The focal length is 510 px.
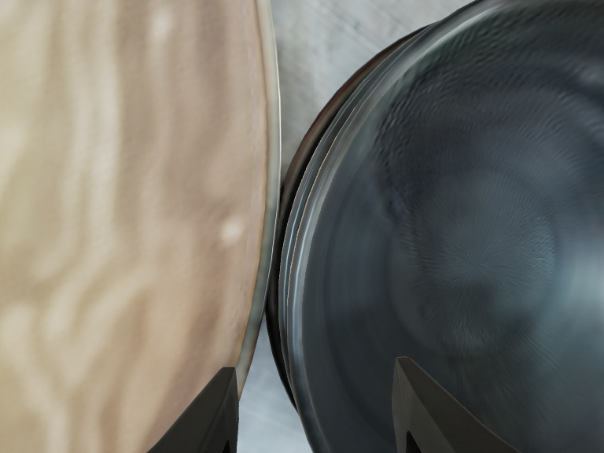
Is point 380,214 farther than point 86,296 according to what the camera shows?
Yes

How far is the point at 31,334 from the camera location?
0.135 m

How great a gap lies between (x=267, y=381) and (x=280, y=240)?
10.0cm

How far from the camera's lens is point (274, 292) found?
157mm

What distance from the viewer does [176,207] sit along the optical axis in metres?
0.142

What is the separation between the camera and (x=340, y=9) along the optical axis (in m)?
0.228

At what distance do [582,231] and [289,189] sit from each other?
12.9cm

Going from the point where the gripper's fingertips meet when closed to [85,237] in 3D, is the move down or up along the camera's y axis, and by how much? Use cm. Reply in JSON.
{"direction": "up", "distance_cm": 3.2}

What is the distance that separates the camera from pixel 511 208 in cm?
20.1

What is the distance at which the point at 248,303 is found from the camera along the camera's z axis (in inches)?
5.93

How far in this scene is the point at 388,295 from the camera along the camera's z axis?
191mm

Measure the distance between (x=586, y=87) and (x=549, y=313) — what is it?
3.58 inches

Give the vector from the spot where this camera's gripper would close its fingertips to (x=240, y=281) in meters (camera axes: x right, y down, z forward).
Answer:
(-0.021, -0.019, 0.038)

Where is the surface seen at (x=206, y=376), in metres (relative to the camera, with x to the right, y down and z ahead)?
(-0.028, 0.044, 0.150)

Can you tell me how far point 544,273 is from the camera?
0.209m

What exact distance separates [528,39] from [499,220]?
0.072 meters

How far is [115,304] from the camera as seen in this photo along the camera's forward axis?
0.460 feet

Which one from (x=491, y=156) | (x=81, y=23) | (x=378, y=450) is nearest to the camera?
(x=81, y=23)

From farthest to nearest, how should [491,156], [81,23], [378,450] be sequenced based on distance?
[491,156], [378,450], [81,23]

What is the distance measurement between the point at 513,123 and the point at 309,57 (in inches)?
3.65

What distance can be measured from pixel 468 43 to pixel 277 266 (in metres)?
0.088

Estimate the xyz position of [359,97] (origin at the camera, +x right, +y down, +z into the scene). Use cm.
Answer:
(1.6, -3.5, 13.8)

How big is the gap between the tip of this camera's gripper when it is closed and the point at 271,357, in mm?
130

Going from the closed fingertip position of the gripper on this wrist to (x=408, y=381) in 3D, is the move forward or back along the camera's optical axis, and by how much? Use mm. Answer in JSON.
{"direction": "back", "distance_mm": 17}

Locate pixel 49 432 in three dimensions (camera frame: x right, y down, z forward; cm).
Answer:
(-6.9, 5.6, 13.9)

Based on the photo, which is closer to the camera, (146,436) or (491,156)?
(146,436)

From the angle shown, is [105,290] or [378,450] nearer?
[105,290]
